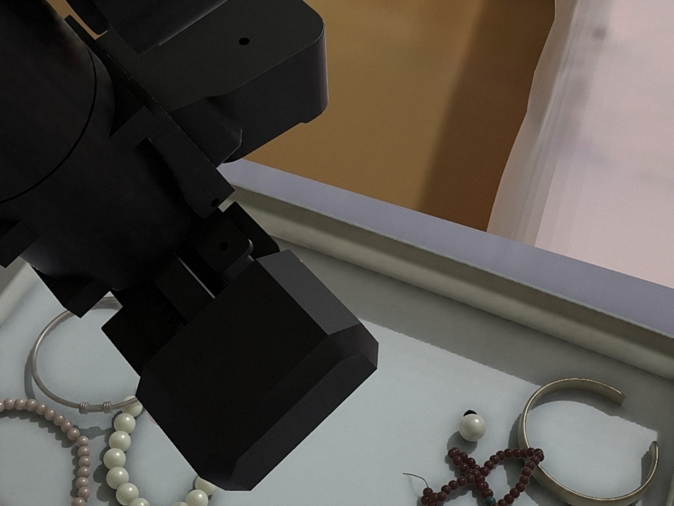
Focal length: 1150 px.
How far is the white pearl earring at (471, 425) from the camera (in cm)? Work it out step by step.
Physical size: about 1.3 cm
Opposite edges: (460, 420), (485, 432)
Size in the image = sqrt((485 - 460)^2 + (432 - 420)^2) = 28 px
Depth = focal length * physical size / size in the image = 1150 * 1.3 / 28 = 53.4 cm
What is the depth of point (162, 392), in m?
0.322
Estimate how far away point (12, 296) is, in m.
0.583
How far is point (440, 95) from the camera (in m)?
1.845
